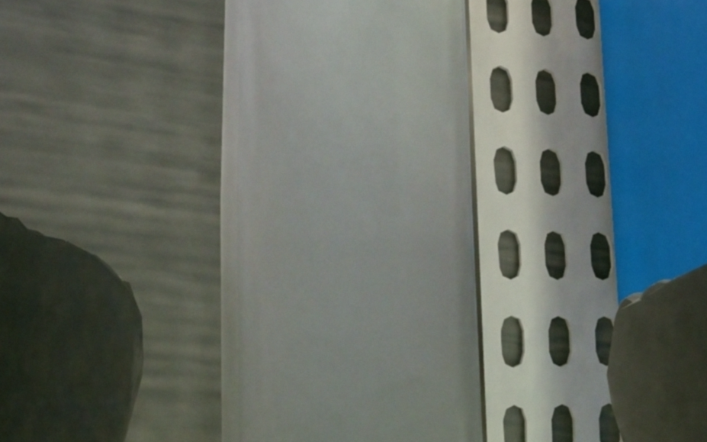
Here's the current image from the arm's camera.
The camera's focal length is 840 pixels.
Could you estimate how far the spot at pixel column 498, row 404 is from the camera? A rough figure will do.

roughly 17 centimeters

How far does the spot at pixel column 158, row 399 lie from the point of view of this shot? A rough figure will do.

roughly 16 centimeters

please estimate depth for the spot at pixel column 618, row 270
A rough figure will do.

roughly 17 centimeters

